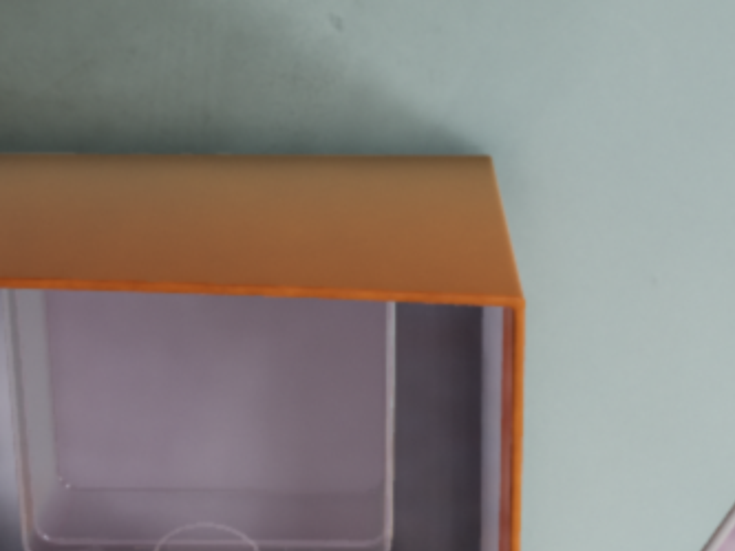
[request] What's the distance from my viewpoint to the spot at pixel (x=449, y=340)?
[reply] 10.5 inches
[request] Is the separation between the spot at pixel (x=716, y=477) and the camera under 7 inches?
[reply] No
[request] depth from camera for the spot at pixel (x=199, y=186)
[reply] 9.3 inches
